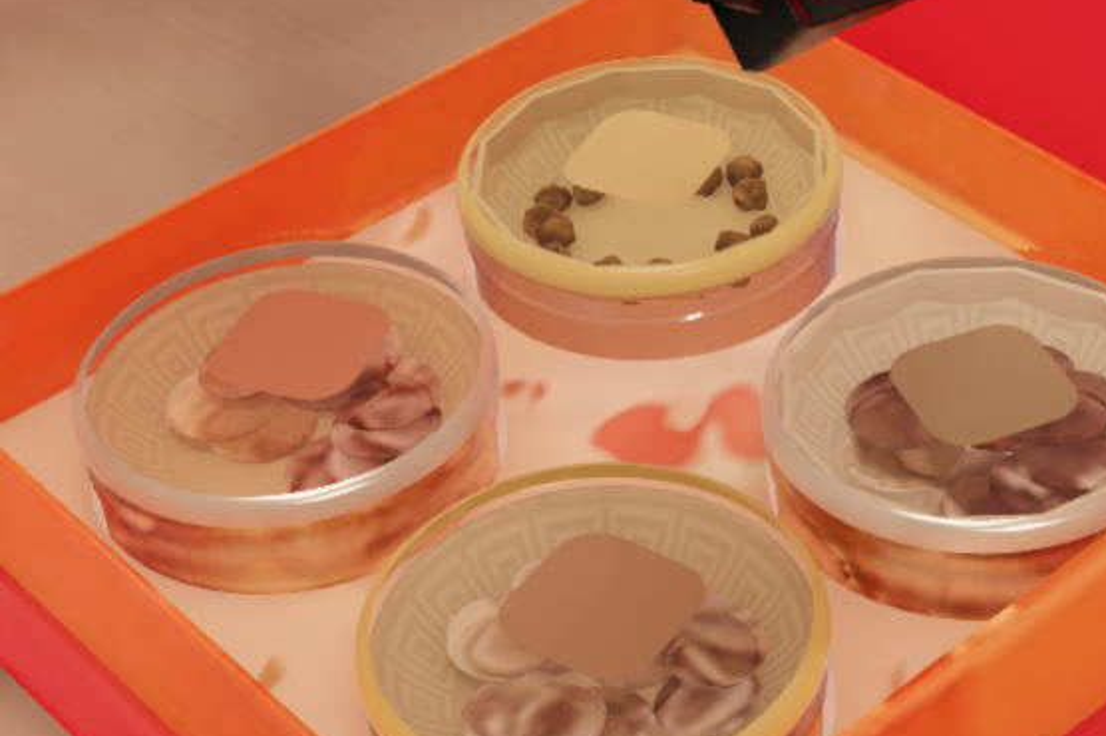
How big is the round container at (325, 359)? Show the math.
Real size ≈ 11.1 cm
Opposite edges: (75, 436), (496, 352)
Size in pixels = sqrt((496 - 75)^2 + (436 - 352)^2) = 429 px
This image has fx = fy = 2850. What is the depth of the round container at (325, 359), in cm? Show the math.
Distance from the camera = focal length * real size / size in pixels = 2850 * 11.1 / 429 = 73.7 cm
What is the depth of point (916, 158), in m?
0.854
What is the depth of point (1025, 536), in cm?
69.6
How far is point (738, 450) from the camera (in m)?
0.768
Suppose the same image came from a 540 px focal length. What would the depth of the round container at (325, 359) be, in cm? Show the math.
Distance from the camera = focal length * real size / size in pixels = 540 * 11.1 / 429 = 14.0 cm
